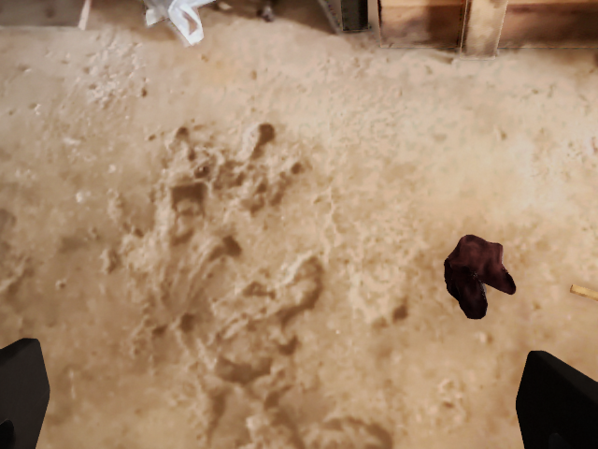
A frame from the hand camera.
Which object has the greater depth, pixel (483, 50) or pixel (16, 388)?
pixel (483, 50)

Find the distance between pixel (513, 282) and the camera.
28.8 inches

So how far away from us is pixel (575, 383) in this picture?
3.8 inches

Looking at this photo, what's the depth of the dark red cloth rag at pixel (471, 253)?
29.2 inches

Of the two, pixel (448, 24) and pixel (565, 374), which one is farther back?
pixel (448, 24)

